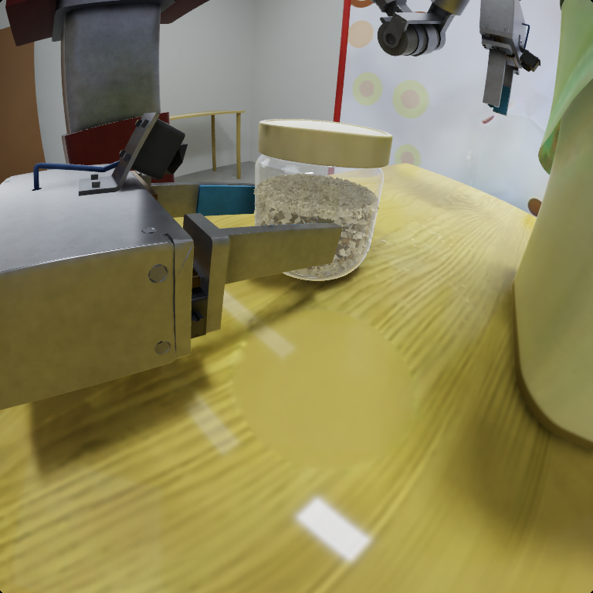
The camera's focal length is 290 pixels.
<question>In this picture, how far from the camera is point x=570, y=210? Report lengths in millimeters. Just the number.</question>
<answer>107</answer>
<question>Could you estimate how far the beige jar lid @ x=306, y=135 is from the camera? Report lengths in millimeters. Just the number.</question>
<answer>128</answer>
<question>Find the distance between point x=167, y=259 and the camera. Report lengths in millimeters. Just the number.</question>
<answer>70</answer>
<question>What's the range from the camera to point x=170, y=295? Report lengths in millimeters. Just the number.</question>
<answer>76</answer>
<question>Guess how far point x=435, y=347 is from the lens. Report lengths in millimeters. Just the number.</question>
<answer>155</answer>
